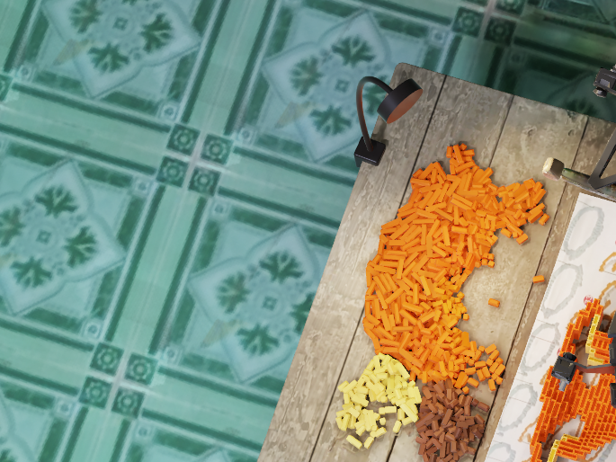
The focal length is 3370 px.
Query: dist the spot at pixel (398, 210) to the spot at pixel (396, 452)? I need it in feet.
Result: 1.1
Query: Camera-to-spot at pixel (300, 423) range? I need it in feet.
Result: 14.1
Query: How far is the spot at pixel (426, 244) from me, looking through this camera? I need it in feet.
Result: 14.3
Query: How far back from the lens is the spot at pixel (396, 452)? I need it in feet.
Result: 14.1
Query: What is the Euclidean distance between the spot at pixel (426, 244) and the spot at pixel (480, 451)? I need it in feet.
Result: 0.9
